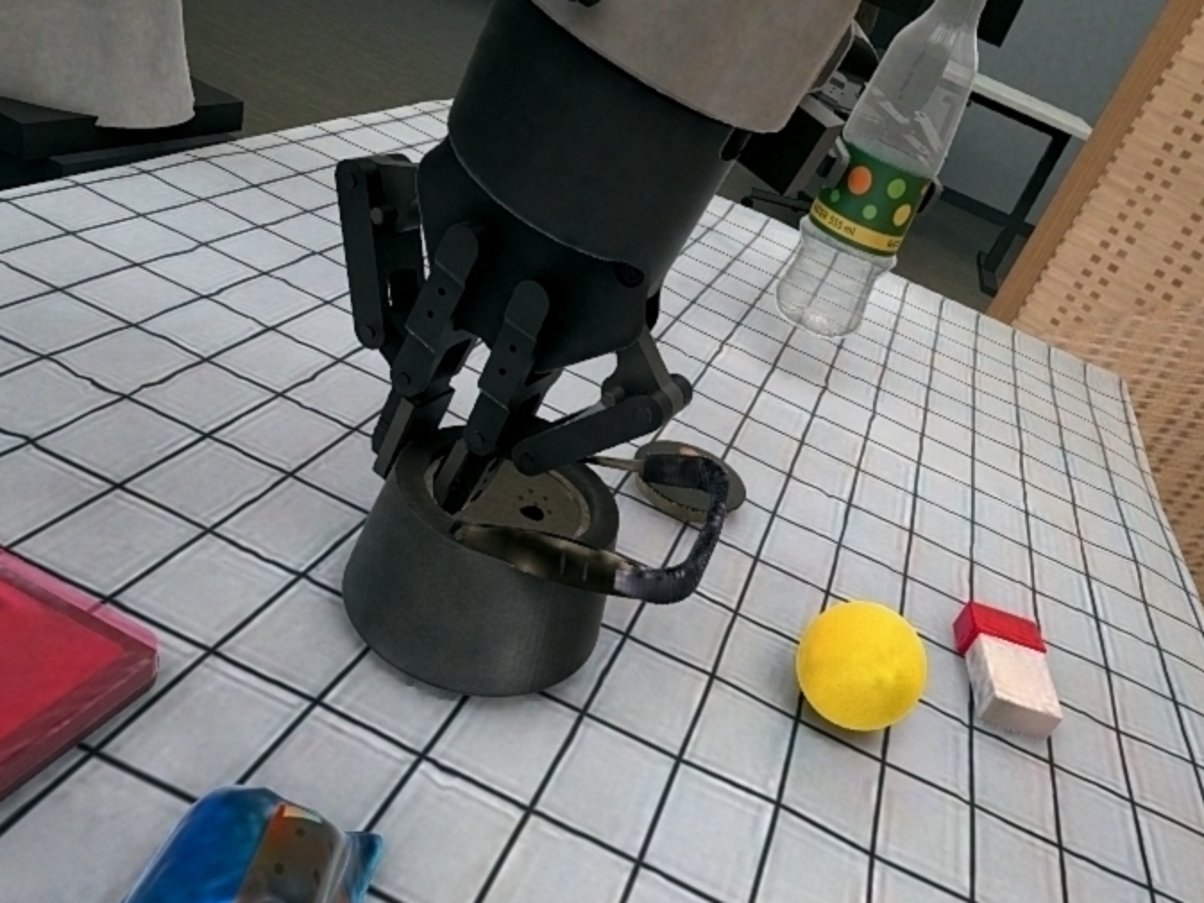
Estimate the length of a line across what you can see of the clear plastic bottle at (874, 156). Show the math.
Physical size ≈ 5.8 cm
Edge pixels: (842, 141), (929, 182)
Size in the image = √((929 − 842)² + (182 − 141)²) = 96 px
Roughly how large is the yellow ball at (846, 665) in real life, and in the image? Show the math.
Physical size ≈ 5.0 cm
Edge pixels: (796, 665), (926, 665)
Size in the image = 926 − 796 = 130 px
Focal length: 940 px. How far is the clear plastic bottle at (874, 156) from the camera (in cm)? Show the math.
Distance from the camera = focal length × physical size / size in the image = 940 × 5.8 / 96 = 56.8 cm
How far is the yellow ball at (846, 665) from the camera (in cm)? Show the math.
Distance from the camera = focal length × physical size / size in the image = 940 × 5.0 / 130 = 36.2 cm
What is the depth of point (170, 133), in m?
0.60
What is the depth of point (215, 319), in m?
0.46
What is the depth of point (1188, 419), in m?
1.05
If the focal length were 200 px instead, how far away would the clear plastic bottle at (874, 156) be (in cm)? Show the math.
Distance from the camera = focal length × physical size / size in the image = 200 × 5.8 / 96 = 12.1 cm
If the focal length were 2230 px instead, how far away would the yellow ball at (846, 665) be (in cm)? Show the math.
Distance from the camera = focal length × physical size / size in the image = 2230 × 5.0 / 130 = 85.8 cm
